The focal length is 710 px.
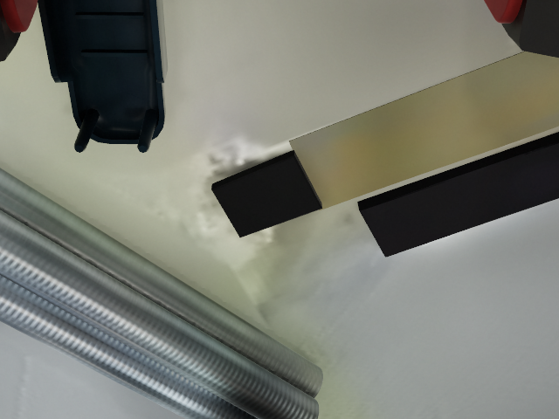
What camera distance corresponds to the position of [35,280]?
0.641ft

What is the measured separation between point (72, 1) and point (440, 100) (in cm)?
10.1

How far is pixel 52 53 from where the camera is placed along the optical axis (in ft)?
0.557

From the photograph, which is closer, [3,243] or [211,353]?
[3,243]

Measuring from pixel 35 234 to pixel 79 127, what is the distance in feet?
0.110

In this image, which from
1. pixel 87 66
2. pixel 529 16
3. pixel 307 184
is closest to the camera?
pixel 529 16

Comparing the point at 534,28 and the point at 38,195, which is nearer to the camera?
the point at 534,28

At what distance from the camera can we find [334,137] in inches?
7.98

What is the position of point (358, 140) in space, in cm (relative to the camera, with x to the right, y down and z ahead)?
(2.3, -2.0, 20.4)

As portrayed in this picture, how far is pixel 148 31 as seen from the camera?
180 mm

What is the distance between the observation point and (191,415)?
0.230 m

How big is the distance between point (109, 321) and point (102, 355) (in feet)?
0.048

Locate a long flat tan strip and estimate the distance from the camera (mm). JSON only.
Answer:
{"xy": [452, 123], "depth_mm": 201}

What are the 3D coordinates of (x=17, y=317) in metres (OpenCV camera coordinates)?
(-0.075, 0.031, 0.202)

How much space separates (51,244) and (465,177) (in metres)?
0.120

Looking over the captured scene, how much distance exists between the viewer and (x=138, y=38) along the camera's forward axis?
0.597 feet

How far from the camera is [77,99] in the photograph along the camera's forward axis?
0.613 ft

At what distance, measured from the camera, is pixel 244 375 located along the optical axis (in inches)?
8.89
